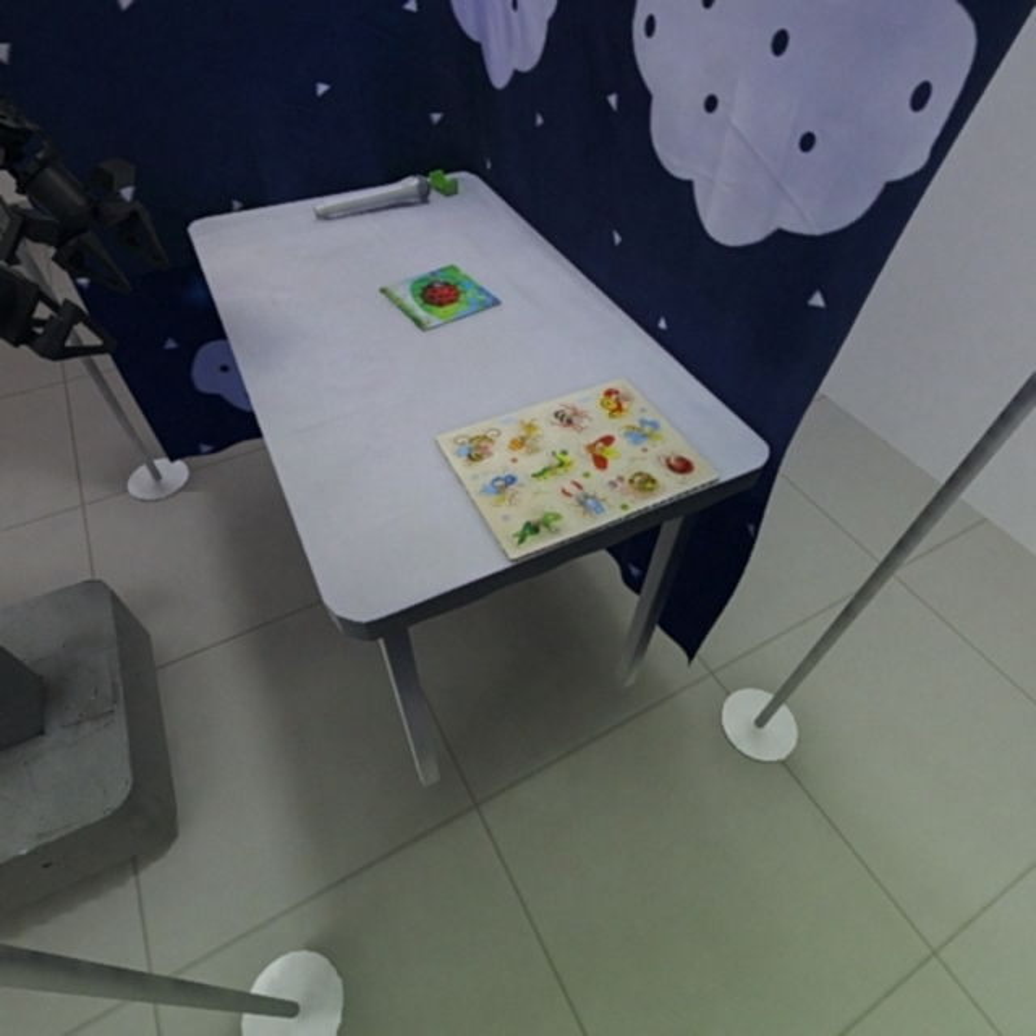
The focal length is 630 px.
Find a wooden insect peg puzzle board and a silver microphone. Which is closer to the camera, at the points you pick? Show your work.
Wooden insect peg puzzle board: at (494, 520), depth ≈ 73.9 cm
Silver microphone: at (415, 186), depth ≈ 124.7 cm
Comparison: 73.9 < 124.7
Closer: wooden insect peg puzzle board
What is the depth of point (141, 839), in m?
1.091
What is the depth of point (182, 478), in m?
1.762
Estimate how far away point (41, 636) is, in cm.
118.3
